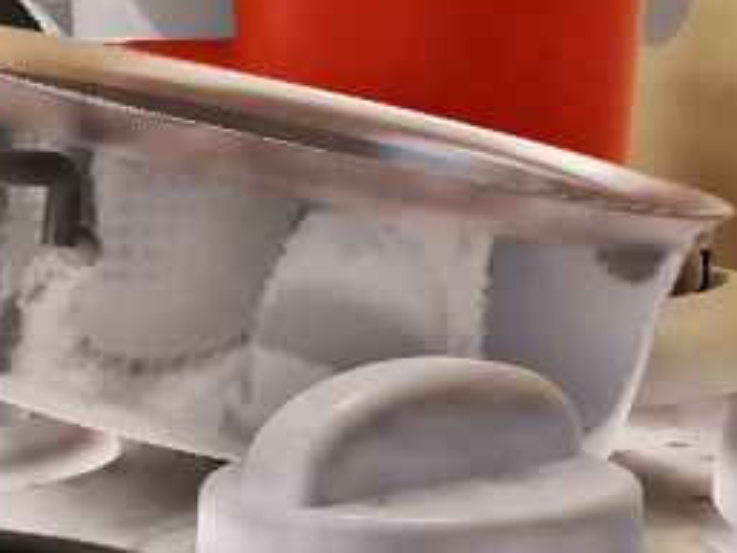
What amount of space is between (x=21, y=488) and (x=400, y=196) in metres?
0.068

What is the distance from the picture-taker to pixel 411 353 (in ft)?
0.628

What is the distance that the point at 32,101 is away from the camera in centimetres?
18.6

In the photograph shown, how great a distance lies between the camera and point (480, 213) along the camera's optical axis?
189 millimetres

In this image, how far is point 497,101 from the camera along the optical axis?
0.300m

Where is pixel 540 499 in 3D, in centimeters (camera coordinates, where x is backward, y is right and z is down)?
(-16.4, 1.3, 1.8)

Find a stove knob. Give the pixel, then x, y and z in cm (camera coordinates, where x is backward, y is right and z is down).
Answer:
(448, 508), at (-16.1, 0.6, 1.8)

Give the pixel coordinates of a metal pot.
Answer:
[41,193]

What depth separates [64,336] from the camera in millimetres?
191

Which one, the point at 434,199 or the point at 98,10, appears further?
the point at 98,10

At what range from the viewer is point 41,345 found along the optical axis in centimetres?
19.2

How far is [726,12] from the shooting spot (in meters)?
0.377

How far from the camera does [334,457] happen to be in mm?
162

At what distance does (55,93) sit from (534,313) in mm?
49

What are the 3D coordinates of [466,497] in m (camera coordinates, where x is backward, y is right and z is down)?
(-0.165, 0.008, 0.017)

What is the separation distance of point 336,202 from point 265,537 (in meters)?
0.036

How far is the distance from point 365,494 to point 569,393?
4.5 cm
